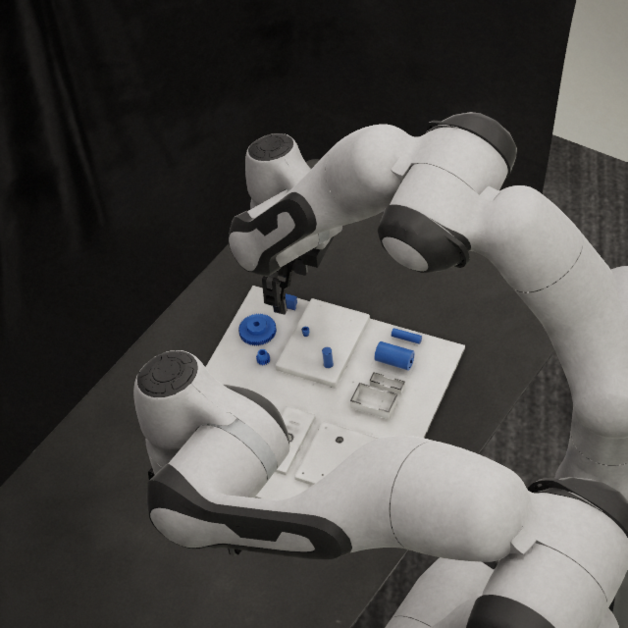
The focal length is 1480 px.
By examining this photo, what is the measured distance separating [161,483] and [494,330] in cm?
100.9

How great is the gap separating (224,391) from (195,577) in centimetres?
66.0

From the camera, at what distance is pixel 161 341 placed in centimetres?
248.2

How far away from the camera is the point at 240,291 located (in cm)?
253.9

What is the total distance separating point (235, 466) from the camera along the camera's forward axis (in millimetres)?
1574

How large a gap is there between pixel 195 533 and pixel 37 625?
0.709 m

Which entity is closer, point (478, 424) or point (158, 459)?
point (158, 459)

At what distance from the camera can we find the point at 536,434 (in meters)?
3.202

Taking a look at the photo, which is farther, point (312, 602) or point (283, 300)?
point (283, 300)

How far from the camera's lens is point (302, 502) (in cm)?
147.3

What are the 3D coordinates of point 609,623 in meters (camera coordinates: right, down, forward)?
(0.293, 0.307, 1.469)

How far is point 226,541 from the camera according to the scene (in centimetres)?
154.3

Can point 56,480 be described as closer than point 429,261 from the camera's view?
No

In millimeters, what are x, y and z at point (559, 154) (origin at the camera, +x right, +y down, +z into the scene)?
(618, -401, 3729)

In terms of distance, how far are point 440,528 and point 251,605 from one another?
0.825m

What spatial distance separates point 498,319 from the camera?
8.065 ft

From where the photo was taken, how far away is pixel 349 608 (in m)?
2.142
